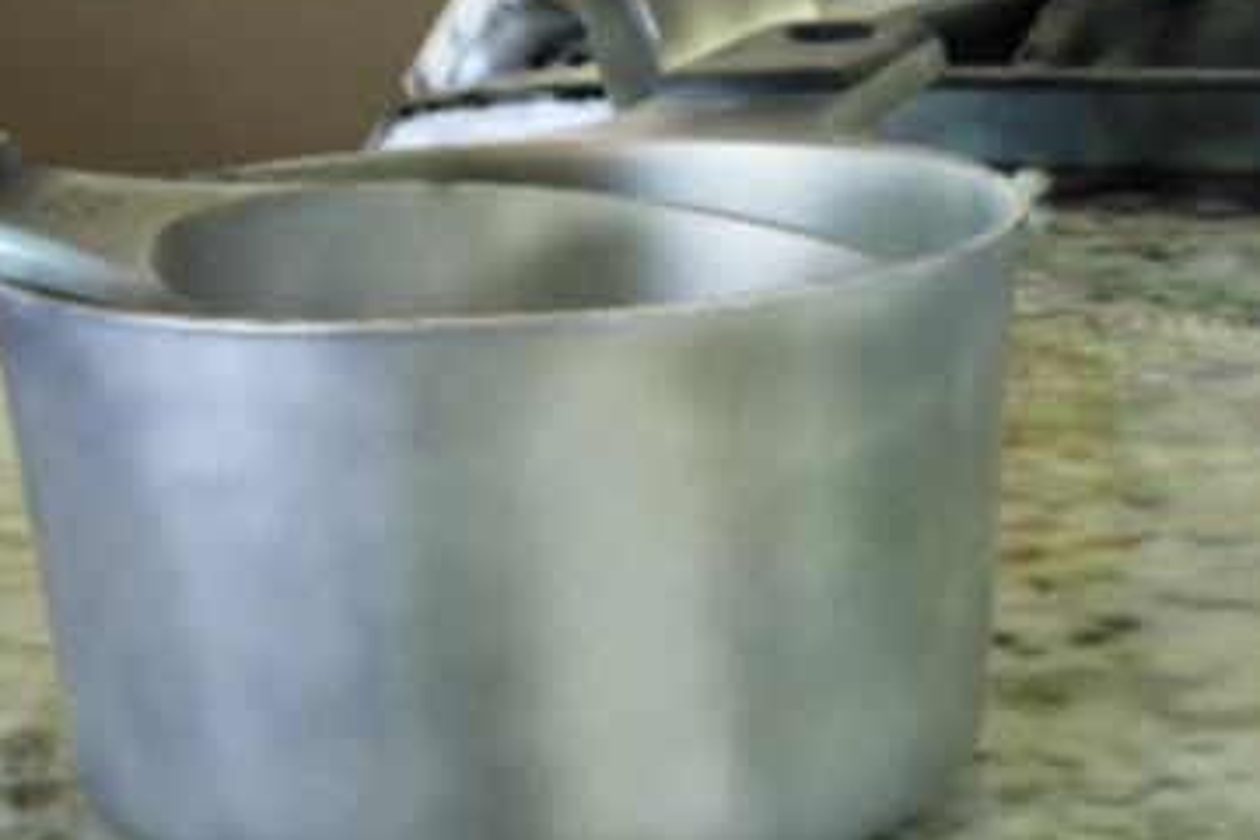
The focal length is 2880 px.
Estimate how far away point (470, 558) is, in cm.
20.4
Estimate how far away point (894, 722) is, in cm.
22.2
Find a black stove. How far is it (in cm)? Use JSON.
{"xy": [1237, 120], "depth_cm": 49.3}
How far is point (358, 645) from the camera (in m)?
0.208
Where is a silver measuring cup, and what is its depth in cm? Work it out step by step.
Location: (432, 729)
Endpoints: (46, 603), (1007, 399)
Size in pixels = √((1007 - 46)² + (603 - 399)²) = 982 px
Real size ≈ 7.6 cm
Depth = focal length × real size / size in pixels = 2880 × 7.6 / 982 = 22.3 cm
